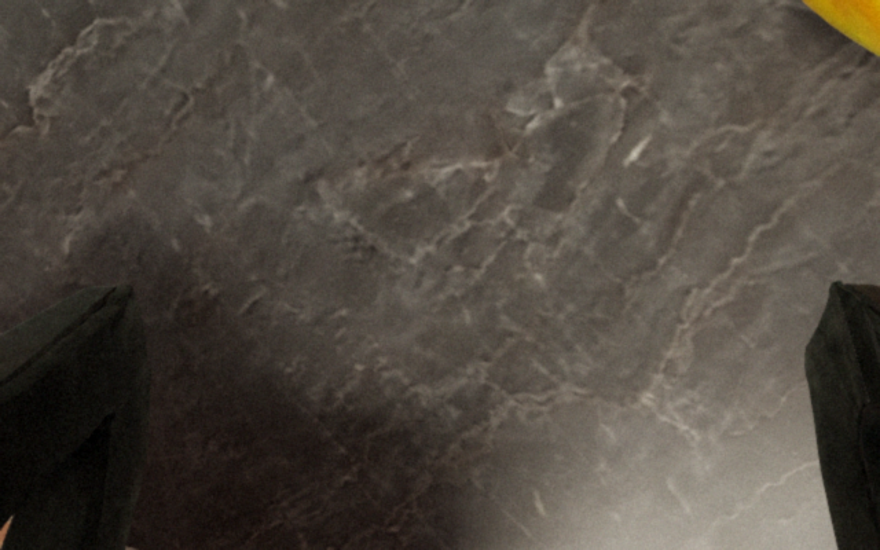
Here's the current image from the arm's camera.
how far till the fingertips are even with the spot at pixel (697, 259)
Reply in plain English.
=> The spot at pixel (697, 259): 9.9 cm.
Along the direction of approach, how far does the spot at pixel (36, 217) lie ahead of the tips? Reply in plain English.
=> Estimated 14.0 cm.
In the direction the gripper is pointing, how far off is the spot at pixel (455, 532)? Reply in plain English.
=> Approx. 8.5 cm.
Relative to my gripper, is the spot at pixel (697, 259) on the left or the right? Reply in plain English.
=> For the spot at pixel (697, 259), it's right.
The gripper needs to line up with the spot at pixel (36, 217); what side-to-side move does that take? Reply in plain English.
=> Estimate: 12.1 cm to the left.
